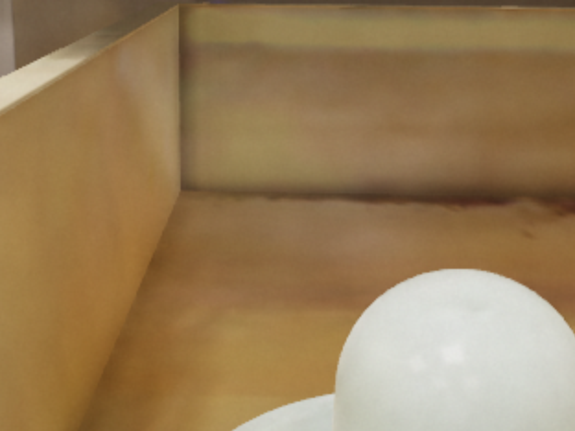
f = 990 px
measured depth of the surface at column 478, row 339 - 6.1 in.
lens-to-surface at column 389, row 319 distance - 6.4 in.
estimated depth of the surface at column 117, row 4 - 17.3 in.
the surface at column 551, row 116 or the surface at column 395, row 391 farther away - The surface at column 551, row 116.
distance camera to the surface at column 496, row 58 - 18.5 in.
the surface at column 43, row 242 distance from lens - 8.2 in.
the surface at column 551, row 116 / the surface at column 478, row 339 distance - 13.5 in.
